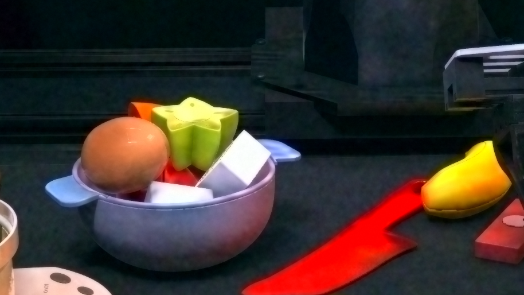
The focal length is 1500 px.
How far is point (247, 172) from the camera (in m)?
0.852
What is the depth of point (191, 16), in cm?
130.4
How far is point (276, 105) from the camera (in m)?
1.040
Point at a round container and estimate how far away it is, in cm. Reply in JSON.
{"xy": [145, 240], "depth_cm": 84.0}
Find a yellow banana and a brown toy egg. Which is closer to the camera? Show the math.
Yellow banana: pixel (466, 175), depth ≈ 93.0 cm
Brown toy egg: pixel (114, 146), depth ≈ 83.7 cm
Depths: 83.7 < 93.0
Closer to the camera: brown toy egg
